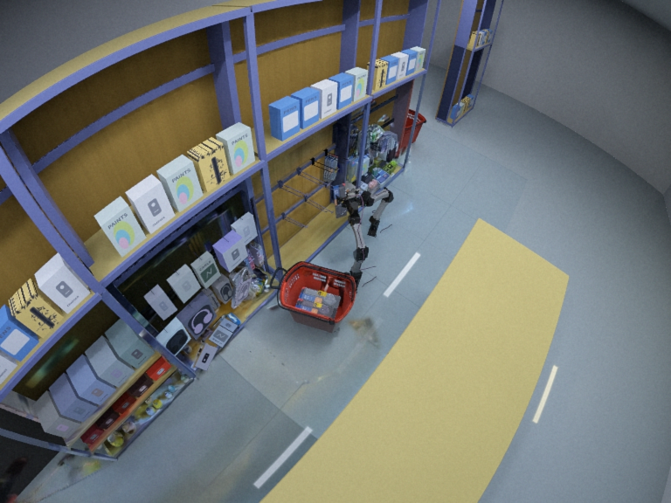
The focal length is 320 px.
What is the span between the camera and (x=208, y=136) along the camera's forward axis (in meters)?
1.528

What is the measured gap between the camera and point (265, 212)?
91.57 inches

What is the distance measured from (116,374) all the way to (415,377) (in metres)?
1.535

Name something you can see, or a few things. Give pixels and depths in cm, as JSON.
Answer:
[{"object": "red basket", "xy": [325, 285], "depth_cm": 232.4}, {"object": "hanging white box", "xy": [241, 228], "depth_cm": 189.7}]

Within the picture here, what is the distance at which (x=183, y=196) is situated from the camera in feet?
4.259

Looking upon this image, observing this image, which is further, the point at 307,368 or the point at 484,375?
the point at 307,368

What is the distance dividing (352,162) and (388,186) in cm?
84.4

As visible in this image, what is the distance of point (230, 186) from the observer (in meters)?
1.451

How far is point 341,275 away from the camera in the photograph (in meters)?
2.194

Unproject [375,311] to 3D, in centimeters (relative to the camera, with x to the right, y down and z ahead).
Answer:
(31.0, 46.7, 247.0)

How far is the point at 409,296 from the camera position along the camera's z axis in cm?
256.2

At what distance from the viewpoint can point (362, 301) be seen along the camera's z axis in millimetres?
2517

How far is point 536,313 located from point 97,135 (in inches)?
88.07

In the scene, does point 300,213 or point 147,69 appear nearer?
point 147,69

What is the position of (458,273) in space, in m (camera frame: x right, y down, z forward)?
(0.639, 0.116, 1.592)

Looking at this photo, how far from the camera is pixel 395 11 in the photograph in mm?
2104

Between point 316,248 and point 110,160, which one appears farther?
point 316,248

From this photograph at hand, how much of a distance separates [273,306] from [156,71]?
6.059 ft
